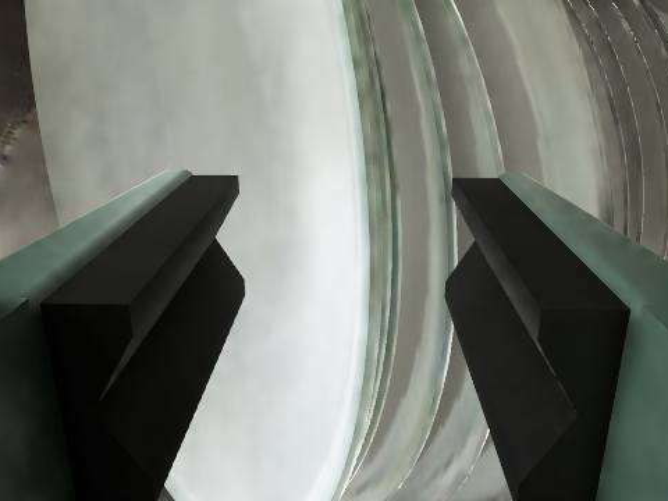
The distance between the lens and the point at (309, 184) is 5.4 in.
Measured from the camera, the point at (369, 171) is 3.9 in away.
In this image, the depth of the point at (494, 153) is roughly 5.4 in.
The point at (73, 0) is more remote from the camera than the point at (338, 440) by 5.2 in.
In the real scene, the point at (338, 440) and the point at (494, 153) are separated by 2.9 in, point to point.
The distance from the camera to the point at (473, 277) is 3.6 in.
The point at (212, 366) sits 3.2 in from the camera.
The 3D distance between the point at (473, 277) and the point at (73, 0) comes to 9.5 in.
